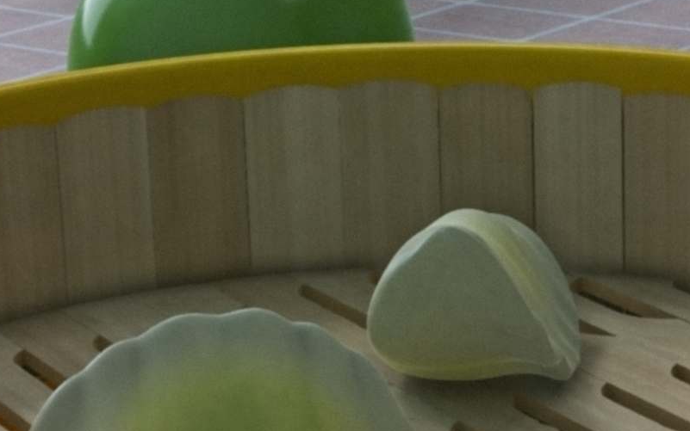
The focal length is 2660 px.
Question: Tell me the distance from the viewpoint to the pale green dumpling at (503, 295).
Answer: In camera coordinates, the pale green dumpling at (503, 295) has a depth of 39 cm.

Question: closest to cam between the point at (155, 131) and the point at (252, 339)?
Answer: Checking the point at (155, 131) against the point at (252, 339), the one with less depth is the point at (252, 339).

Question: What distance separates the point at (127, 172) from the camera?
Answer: Measured from the camera, the point at (127, 172) is 46 cm away.

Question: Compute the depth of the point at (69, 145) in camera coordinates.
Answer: The point at (69, 145) appears at a camera distance of 46 cm.

